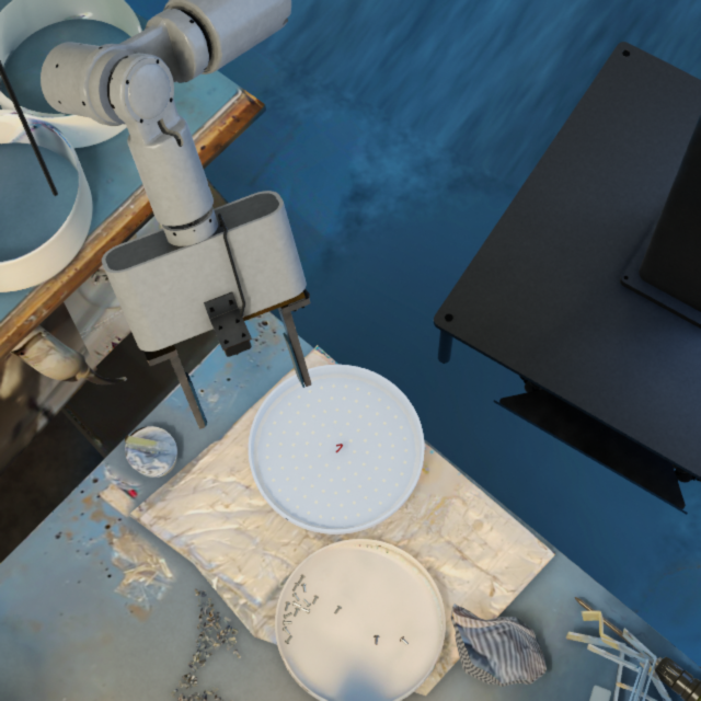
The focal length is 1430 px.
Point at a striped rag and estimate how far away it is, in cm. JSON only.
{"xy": [502, 644], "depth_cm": 132.5}
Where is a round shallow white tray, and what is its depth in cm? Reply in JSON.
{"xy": [363, 450], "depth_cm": 143.8}
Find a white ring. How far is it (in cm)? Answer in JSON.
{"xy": [26, 269], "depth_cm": 150.4}
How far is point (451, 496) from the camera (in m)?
1.44
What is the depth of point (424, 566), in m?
1.41
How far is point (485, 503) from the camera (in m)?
1.43
